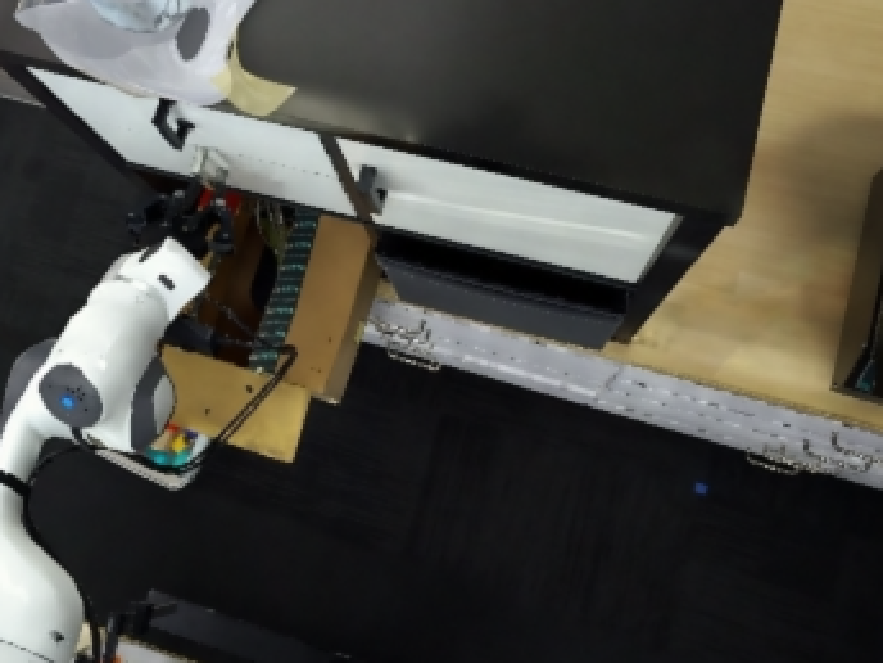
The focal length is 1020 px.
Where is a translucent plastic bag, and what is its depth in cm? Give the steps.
Pixel: (173, 55)
Opposite edges: (26, 25), (248, 8)
Apparent size = √((248 − 26)² + (25 − 8)²) = 223 px
Actual size ≈ 21.3 cm
Distance from the camera = focal length × actual size / apparent size = 1020 × 21.3 / 223 = 97.4 cm
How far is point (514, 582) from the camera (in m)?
2.315
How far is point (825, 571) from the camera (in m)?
2.216
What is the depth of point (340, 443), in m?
2.468
